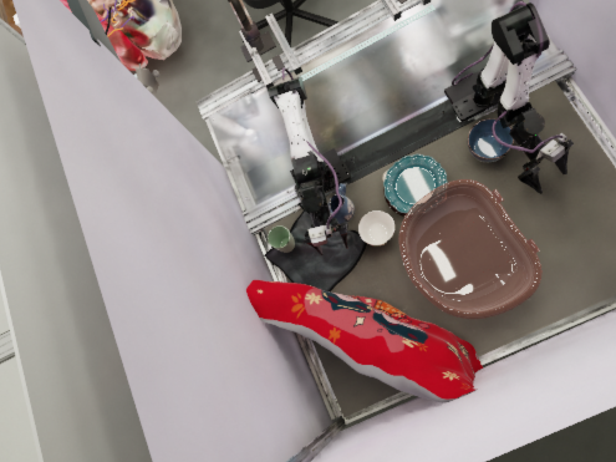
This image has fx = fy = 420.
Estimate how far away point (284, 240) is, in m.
1.502
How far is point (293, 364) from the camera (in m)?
1.269
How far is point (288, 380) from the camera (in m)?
1.147
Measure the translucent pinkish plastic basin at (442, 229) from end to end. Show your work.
Physical span ~ 42.3 cm
Edges: (425, 195), (508, 311)
Apparent span = sqrt((508 - 425)**2 + (311 - 195)**2) = 143 px
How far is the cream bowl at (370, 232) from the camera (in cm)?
140.0
